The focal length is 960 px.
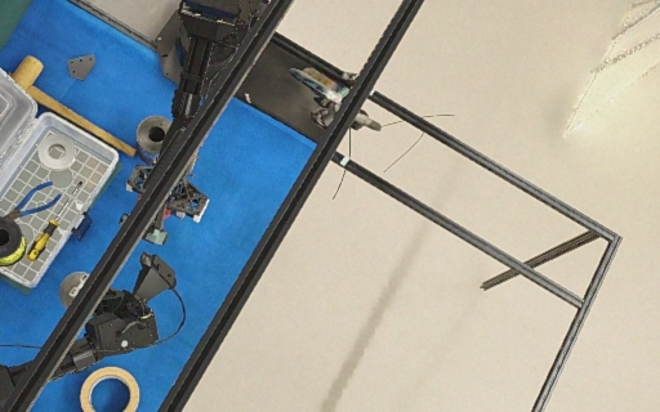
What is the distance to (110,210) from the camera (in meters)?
1.949

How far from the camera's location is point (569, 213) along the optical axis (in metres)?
2.135

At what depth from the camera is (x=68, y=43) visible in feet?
6.626

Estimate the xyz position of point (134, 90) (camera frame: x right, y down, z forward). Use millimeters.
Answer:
(-413, -244, 2023)

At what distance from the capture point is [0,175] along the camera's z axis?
6.047 ft

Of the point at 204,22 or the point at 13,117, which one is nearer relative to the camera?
the point at 204,22

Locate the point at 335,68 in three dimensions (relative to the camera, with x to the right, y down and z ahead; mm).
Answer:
(13, -303, 2108)

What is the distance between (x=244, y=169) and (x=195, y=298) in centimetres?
29.4

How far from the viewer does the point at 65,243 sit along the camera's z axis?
191.2cm

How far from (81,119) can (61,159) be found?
0.317ft

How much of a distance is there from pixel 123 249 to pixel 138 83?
46.09 inches

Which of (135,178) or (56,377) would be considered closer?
(56,377)

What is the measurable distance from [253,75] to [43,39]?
1.467 feet

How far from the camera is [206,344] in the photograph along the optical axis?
36.06 inches

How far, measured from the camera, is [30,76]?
1948mm

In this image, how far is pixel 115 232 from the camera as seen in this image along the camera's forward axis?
1.940m

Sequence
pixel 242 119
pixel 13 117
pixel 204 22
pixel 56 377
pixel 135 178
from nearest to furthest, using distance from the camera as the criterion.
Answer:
pixel 56 377 < pixel 204 22 < pixel 135 178 < pixel 13 117 < pixel 242 119
